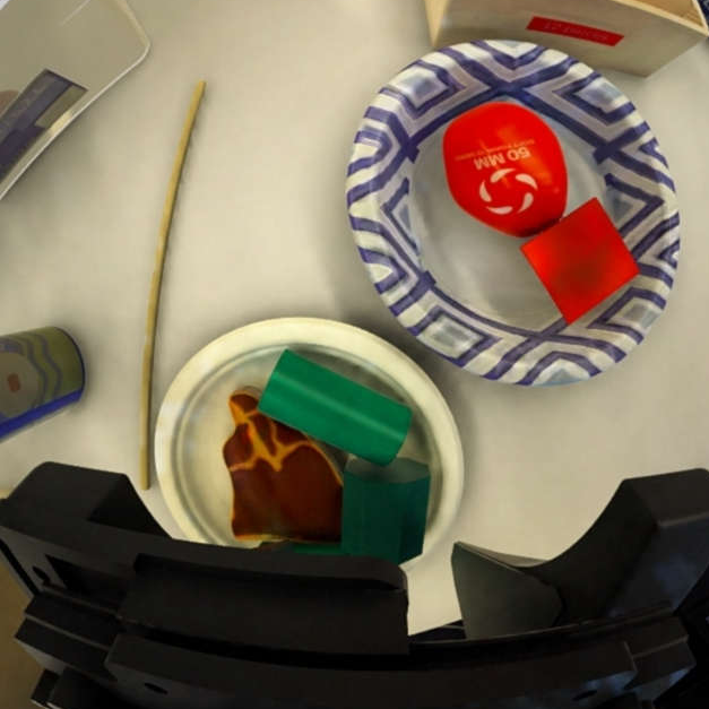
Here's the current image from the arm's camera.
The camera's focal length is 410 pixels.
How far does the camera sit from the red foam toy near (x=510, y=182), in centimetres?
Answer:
Approximately 13.0 centimetres.
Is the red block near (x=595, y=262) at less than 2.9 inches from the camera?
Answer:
nope
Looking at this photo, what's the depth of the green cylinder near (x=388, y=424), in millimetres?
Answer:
162 millimetres.
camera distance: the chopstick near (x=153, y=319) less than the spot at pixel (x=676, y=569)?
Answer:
nope
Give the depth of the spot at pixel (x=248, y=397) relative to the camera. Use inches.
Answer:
7.1 inches.
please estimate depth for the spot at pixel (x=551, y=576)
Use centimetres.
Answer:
I'd estimate 6.6 centimetres.
